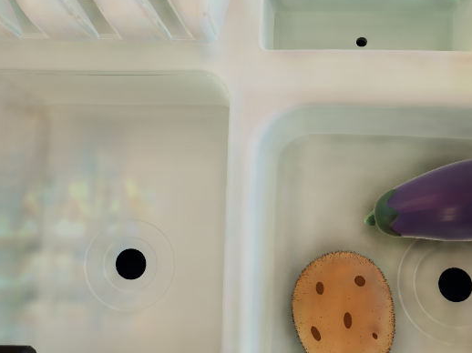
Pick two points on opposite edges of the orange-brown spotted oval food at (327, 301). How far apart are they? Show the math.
True size ≈ 4.8 cm
Opposite edges: (292, 301), (393, 301)
Size in the image = 393 - 292 = 101 px
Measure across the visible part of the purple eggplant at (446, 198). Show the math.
True size ≈ 3.6 cm
Opposite edges: (442, 166), (453, 241)
Size in the image = sqrt((453 - 442)^2 + (241 - 166)^2) = 76 px
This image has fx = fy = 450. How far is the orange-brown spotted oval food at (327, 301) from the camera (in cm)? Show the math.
Depth = focal length * true size / size in the image = 450 * 4.8 / 101 = 21.4 cm
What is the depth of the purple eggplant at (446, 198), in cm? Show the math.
Depth = focal length * true size / size in the image = 450 * 3.6 / 76 = 21.3 cm
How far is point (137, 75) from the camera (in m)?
0.200
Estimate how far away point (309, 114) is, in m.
0.206
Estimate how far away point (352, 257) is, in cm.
21.6
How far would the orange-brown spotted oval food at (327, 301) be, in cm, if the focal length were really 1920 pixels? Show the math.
Depth = focal length * true size / size in the image = 1920 * 4.8 / 101 = 91.2 cm
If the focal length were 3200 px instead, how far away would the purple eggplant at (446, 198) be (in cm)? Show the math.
Depth = focal length * true size / size in the image = 3200 * 3.6 / 76 = 151.6 cm
